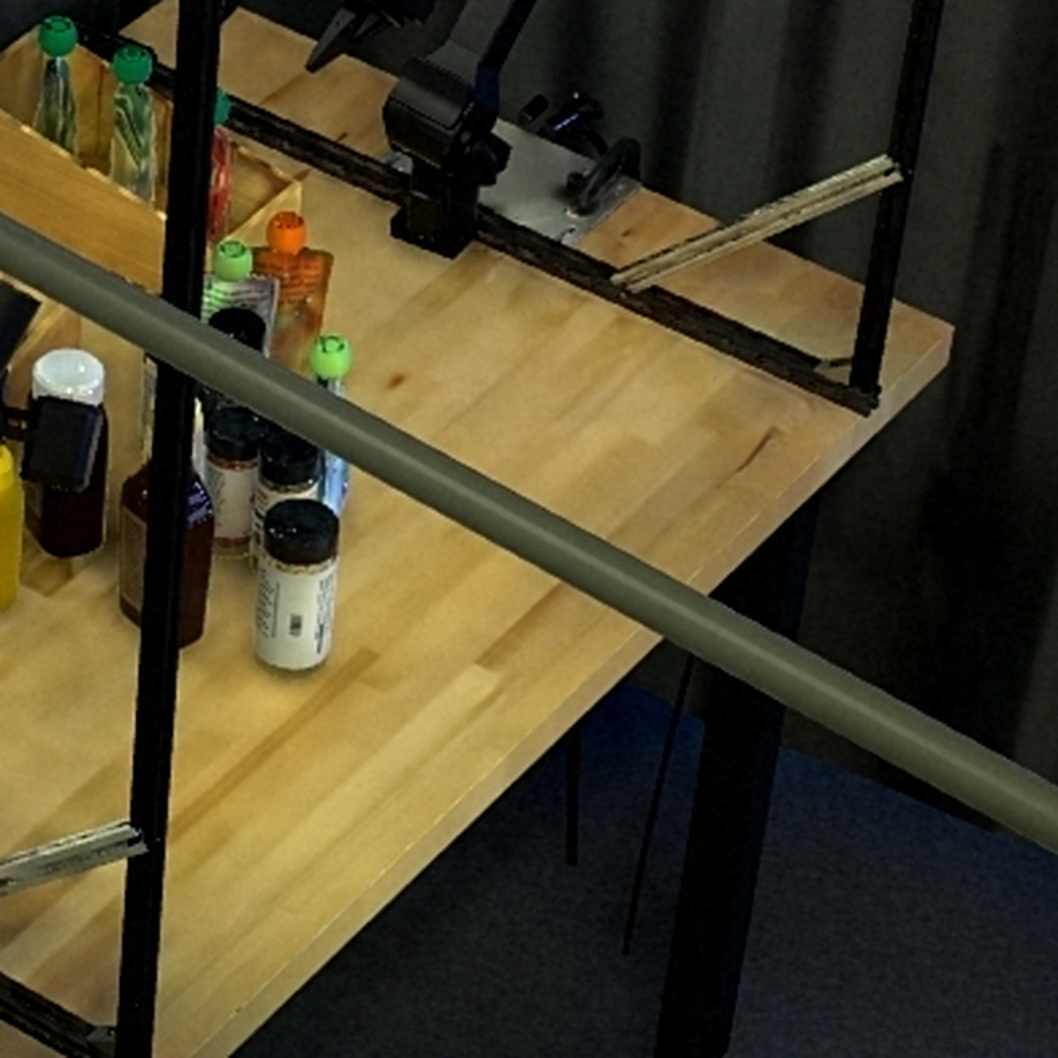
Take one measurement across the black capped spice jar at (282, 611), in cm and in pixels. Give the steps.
Actual size ≈ 5.6 cm
Edges: (255, 609), (333, 616)
Size in the image = sqrt((333 - 255)^2 + (616 - 609)^2) = 78 px
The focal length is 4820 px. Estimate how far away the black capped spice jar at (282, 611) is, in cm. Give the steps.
Distance = focal length * actual size / size in the image = 4820 * 5.6 / 78 = 346.1 cm
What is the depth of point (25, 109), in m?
3.951
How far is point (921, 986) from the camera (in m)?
4.387
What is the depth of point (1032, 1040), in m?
4.340
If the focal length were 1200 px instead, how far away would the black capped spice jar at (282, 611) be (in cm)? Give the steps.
Distance = focal length * actual size / size in the image = 1200 * 5.6 / 78 = 86.2 cm
